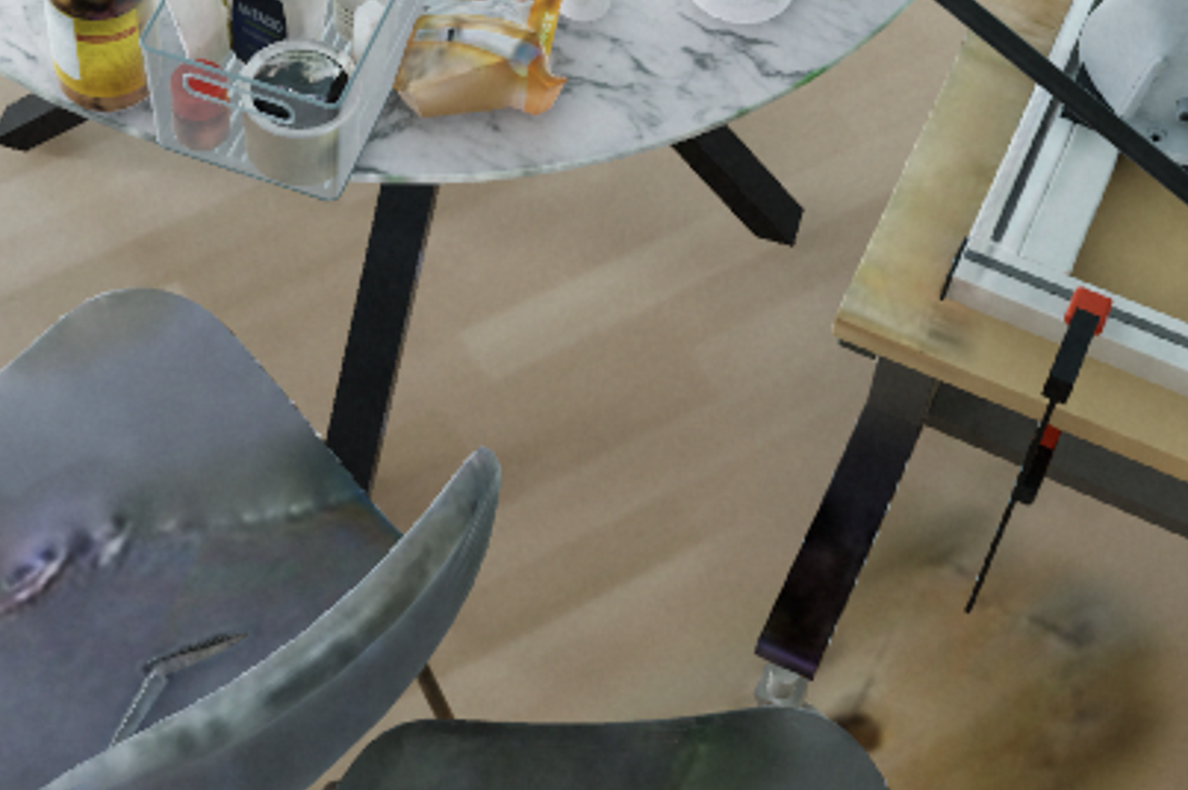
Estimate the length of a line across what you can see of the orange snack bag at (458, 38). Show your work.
True span: about 10.9 cm
Edge pixels: (406, 40), (553, 36)
Apparent span = sqrt((553 - 406)^2 + (40 - 36)^2) = 147 px
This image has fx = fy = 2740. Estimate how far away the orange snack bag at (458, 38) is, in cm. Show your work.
Depth = focal length * true span / apparent span = 2740 * 10.9 / 147 = 203.2 cm
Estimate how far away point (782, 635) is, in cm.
241.9
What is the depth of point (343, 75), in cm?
196.5
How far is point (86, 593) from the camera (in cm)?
207.6
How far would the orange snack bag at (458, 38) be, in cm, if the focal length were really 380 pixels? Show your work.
Depth = focal length * true span / apparent span = 380 * 10.9 / 147 = 28.2 cm
